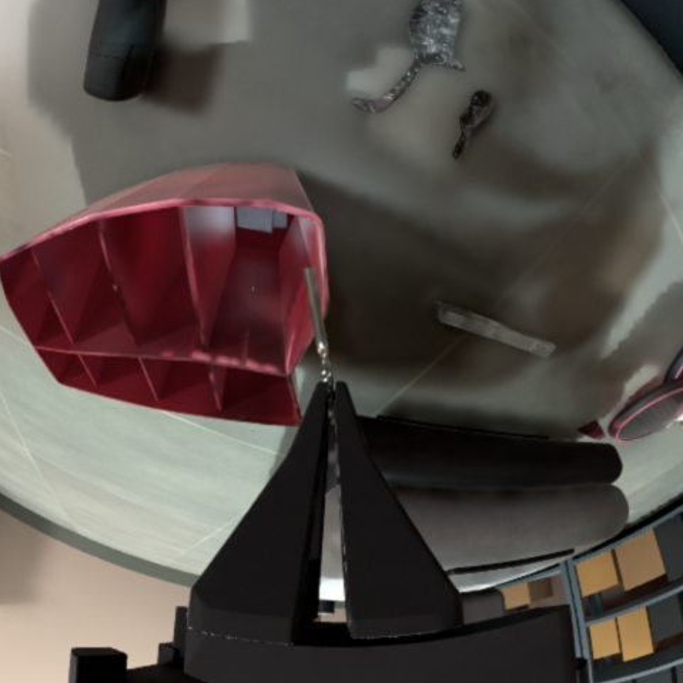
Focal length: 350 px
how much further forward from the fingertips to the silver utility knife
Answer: 16.3 centimetres
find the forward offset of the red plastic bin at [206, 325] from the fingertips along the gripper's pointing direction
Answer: 6.3 centimetres
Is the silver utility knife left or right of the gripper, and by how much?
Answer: 14.5 centimetres right
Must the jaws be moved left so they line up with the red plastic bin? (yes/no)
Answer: yes
